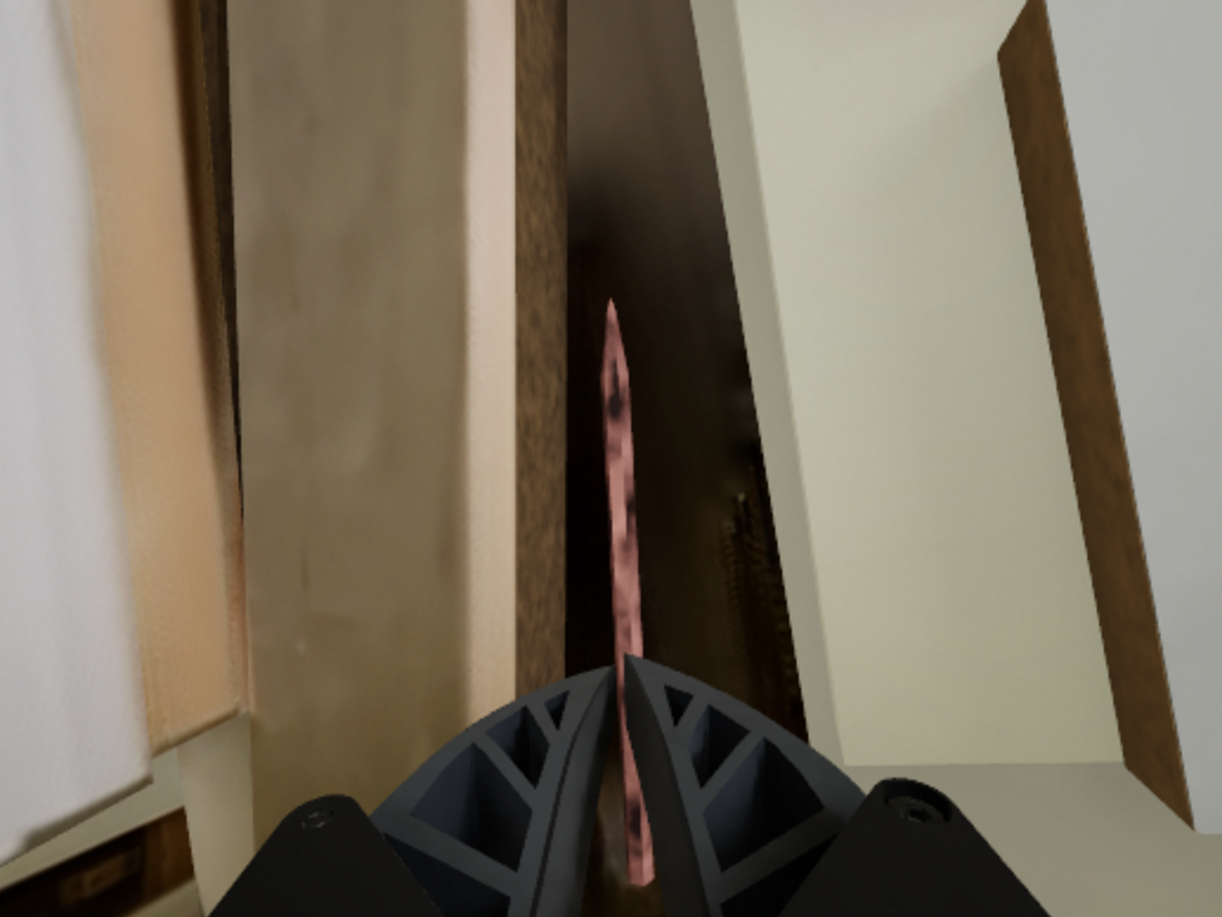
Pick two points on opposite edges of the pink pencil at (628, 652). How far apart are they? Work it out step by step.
Actual span ≈ 15.0 cm
Edges: (610, 297), (641, 886)
Span in pixels = √((641 - 610)² + (886 - 297)²) = 590 px
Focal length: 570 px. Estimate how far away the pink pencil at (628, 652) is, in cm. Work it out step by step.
Distance = focal length · actual span / span in pixels = 570 · 15.0 / 590 = 14.5 cm
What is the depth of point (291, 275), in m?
0.11
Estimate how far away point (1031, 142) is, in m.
0.09
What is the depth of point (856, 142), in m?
0.10
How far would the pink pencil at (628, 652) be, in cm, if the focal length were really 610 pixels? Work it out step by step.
Distance = focal length · actual span / span in pixels = 610 · 15.0 / 590 = 15.5 cm
